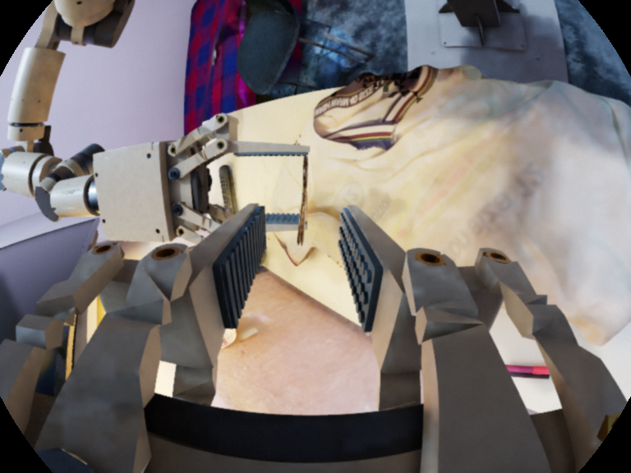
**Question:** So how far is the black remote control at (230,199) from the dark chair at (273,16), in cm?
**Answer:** 87.1 cm

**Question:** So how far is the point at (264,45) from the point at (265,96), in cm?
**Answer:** 33.1 cm

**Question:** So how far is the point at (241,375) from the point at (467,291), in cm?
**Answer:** 34.1 cm

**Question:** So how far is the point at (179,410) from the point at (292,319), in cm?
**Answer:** 41.8 cm

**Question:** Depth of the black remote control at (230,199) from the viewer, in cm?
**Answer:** 57.9 cm

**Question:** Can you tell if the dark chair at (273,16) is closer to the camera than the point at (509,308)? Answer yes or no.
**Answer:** No

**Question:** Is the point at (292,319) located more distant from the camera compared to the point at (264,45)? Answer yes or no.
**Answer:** No

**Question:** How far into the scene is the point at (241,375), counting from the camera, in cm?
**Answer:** 28.9 cm

